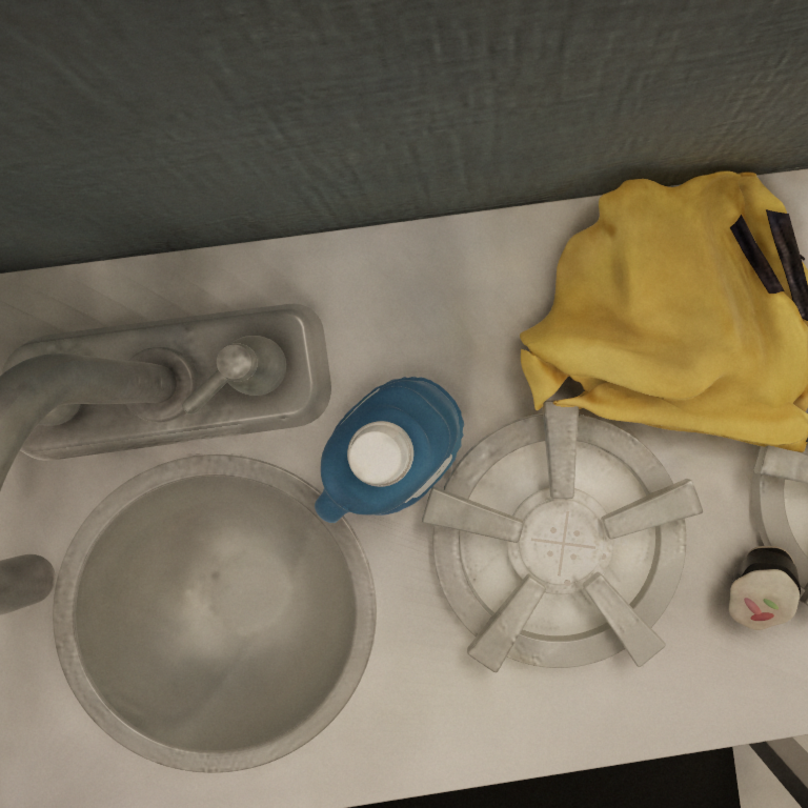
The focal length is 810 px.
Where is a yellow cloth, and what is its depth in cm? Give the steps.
Location: (734, 344)
Opposite edges: (660, 428), (701, 175)
Size in the image = √((701 − 660)² + (428 − 175)²) = 256 px
Real size ≈ 12.3 cm
Depth = focal length × real size ÷ size in the image = 810 × 12.3 ÷ 256 = 38.9 cm
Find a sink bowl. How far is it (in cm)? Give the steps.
Location: (165, 633)
Opposite edges: (101, 500), (327, 726)
Size in the image = √((327 − 101)² + (726 − 500)²) = 320 px
Real size ≈ 16.1 cm
Depth = focal length × real size ÷ size in the image = 810 × 16.1 ÷ 320 = 40.8 cm
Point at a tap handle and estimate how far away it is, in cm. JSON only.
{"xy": [264, 363], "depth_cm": 36.8}
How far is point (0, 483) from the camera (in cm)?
25.5
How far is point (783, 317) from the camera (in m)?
0.41
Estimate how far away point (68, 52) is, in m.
0.20
